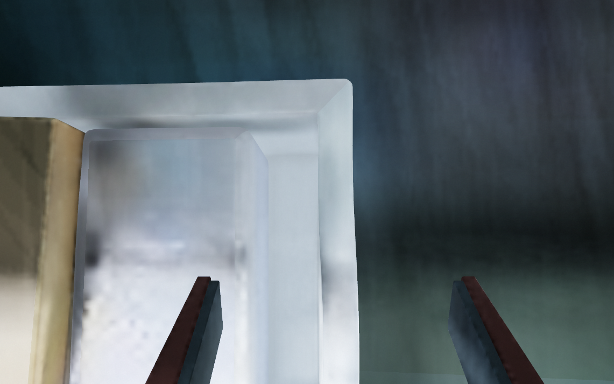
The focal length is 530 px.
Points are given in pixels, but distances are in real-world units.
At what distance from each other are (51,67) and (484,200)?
11.43 inches

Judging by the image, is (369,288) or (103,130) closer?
(103,130)

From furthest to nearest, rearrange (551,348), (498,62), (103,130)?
(498,62), (551,348), (103,130)

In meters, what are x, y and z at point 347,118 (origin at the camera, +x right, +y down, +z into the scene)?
(0.017, -0.031, 0.224)

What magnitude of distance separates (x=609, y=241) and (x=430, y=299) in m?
0.116

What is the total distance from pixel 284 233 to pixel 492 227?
0.420 feet

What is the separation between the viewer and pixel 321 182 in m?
0.221

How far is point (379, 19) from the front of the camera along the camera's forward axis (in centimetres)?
34.2

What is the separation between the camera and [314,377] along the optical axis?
0.989 feet

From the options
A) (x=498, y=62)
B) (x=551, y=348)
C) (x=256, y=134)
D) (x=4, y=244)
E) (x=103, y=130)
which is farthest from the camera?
(x=498, y=62)

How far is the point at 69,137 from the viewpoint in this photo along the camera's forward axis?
0.751ft

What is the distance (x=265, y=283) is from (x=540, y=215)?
0.572 feet

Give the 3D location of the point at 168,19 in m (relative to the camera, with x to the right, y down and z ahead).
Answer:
(-0.091, -0.113, 0.346)

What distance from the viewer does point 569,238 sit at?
32.2 cm

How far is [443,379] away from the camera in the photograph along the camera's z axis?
0.315 metres

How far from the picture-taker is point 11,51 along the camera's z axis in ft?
1.141

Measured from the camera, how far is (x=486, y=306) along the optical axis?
15.7 cm

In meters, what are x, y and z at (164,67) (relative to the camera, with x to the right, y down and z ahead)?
(-0.093, -0.081, 0.343)

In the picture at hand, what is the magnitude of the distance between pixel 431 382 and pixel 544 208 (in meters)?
0.127

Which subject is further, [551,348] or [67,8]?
[67,8]

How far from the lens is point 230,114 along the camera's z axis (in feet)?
0.744

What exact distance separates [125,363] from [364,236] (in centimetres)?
15.7
